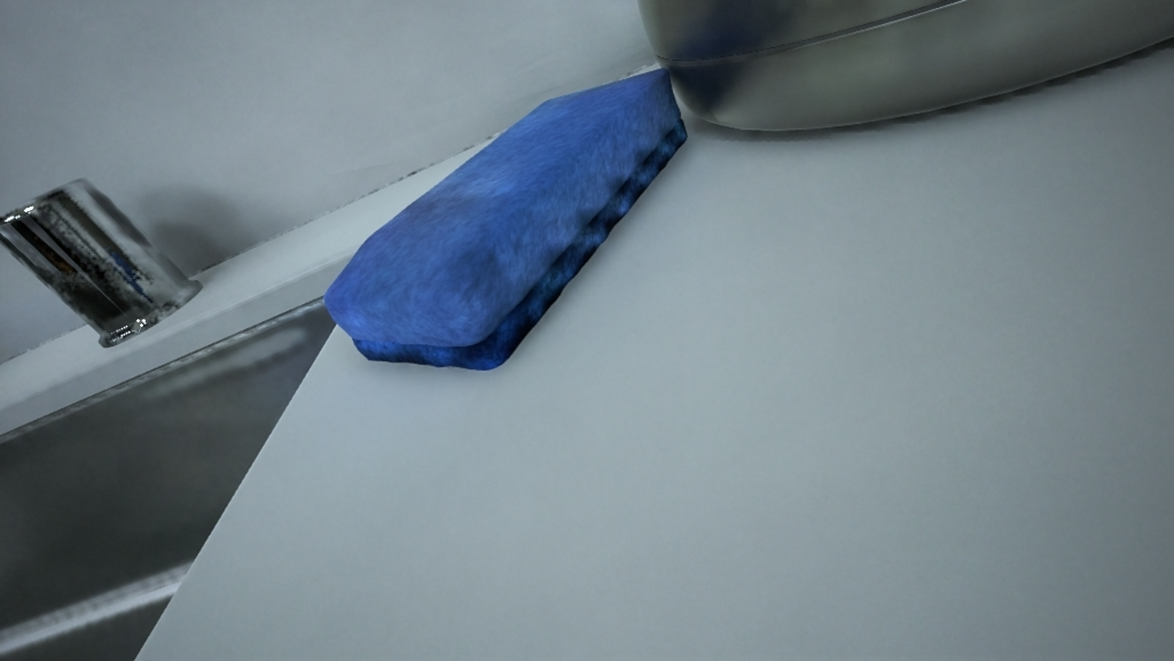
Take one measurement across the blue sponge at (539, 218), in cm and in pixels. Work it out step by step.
Actual size ≈ 11.1 cm
Endpoints: (364, 356), (679, 108)
Size in the image = √((679 - 364)² + (356 - 108)²) = 401 px
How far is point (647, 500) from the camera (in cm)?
7.0
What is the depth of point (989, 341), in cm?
6.9
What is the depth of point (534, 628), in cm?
6.2
